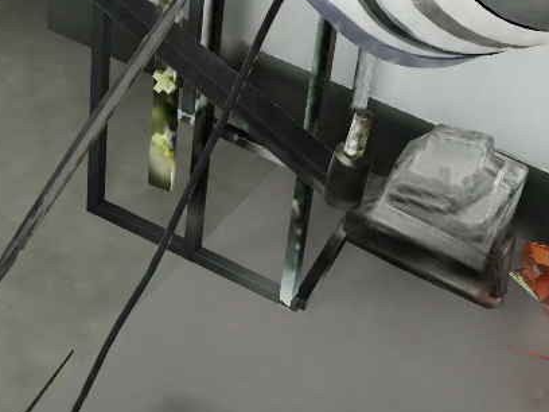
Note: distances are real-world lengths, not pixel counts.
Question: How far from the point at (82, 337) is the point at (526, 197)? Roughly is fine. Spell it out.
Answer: seventy-seven centimetres

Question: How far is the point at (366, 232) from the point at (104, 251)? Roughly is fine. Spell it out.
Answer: forty-three centimetres

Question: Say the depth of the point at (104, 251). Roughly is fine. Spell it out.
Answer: two hundred fifty-two centimetres

